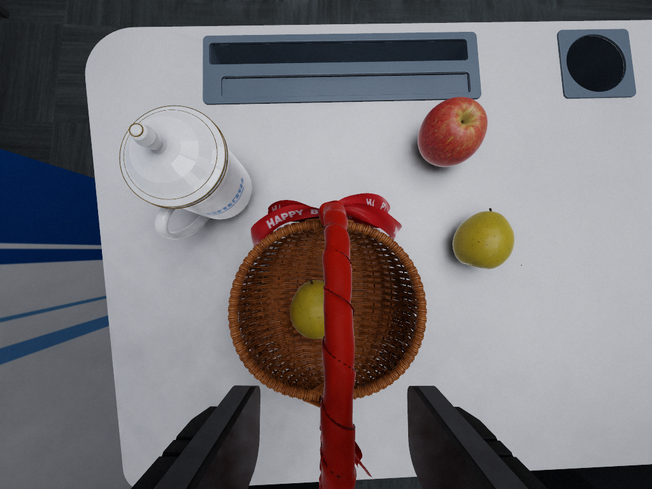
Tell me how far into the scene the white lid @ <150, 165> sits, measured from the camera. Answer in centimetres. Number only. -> 17.6
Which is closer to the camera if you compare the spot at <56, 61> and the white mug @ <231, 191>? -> white mug @ <231, 191>
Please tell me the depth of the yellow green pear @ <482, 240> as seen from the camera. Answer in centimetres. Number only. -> 24.1
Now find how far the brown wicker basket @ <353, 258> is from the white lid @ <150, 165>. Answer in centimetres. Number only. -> 21.3
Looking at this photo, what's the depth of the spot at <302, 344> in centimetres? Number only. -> 25.8
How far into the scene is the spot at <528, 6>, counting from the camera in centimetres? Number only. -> 113.8
